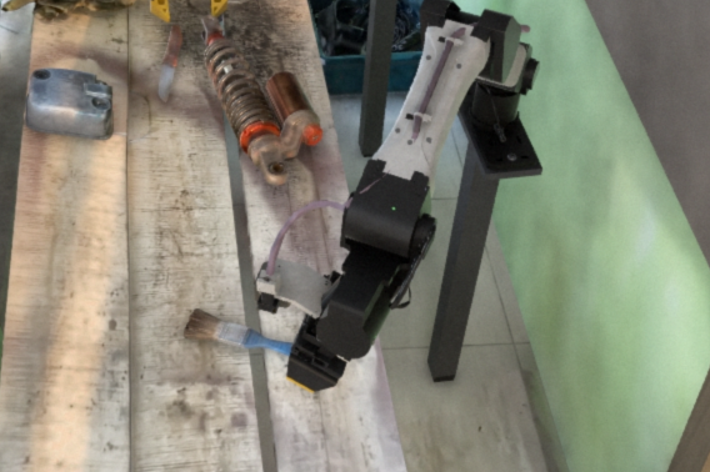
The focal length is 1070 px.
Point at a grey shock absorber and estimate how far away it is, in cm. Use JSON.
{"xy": [269, 146], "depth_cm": 140.6}
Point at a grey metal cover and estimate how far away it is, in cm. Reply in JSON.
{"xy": [78, 96], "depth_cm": 142.9}
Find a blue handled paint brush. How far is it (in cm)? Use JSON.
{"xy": [214, 331], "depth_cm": 124.5}
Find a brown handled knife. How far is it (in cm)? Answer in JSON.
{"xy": [170, 68], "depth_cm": 158.1}
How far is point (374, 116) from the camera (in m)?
2.266
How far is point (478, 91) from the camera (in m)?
1.461
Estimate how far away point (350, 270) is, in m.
1.036
